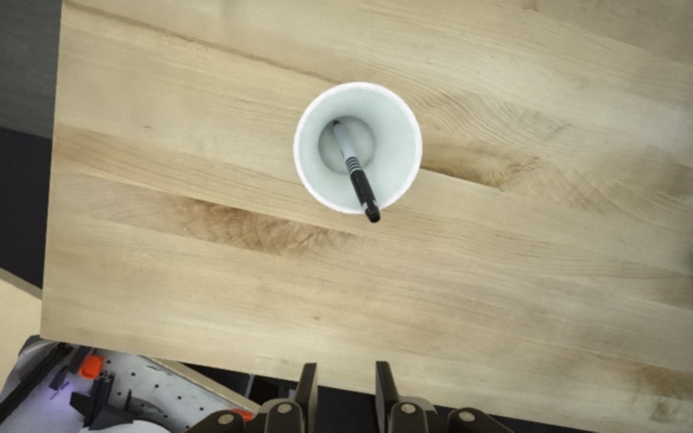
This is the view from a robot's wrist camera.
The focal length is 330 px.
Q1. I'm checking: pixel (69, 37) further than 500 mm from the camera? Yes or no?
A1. No.

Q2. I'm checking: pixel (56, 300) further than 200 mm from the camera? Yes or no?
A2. Yes.

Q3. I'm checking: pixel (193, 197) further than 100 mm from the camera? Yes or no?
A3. Yes.

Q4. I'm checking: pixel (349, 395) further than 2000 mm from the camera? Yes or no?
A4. No.

